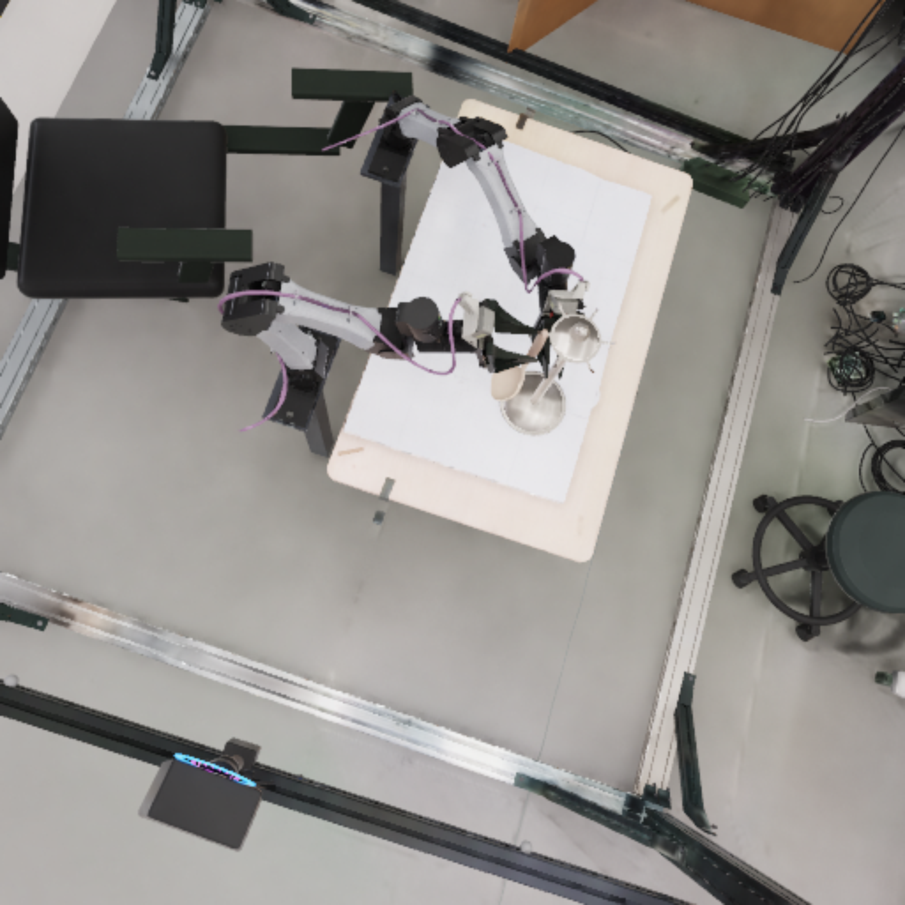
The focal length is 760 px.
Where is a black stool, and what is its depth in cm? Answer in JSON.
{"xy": [861, 532], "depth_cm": 187.8}
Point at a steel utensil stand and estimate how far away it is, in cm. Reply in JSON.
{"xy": [538, 402], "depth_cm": 163.1}
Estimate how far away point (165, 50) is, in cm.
243.6
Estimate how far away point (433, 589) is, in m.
2.196
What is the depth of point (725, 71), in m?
2.703
